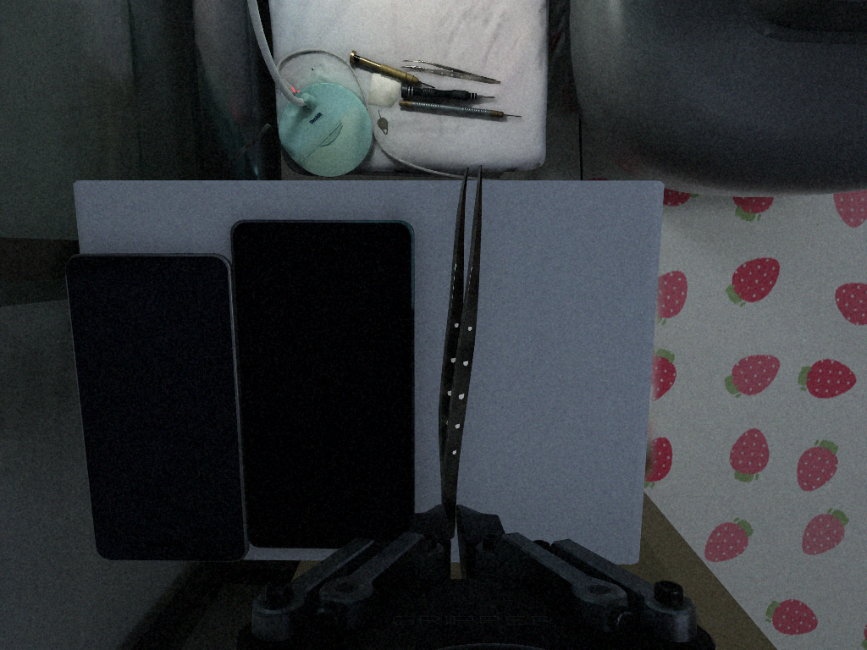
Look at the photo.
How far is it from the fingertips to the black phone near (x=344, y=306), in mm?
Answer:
About 100mm
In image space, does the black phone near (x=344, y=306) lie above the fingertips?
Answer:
Yes
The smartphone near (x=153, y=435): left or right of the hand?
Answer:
Left
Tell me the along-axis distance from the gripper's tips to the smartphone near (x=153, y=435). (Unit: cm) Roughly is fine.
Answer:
About 4cm
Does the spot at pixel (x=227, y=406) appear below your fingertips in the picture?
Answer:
No
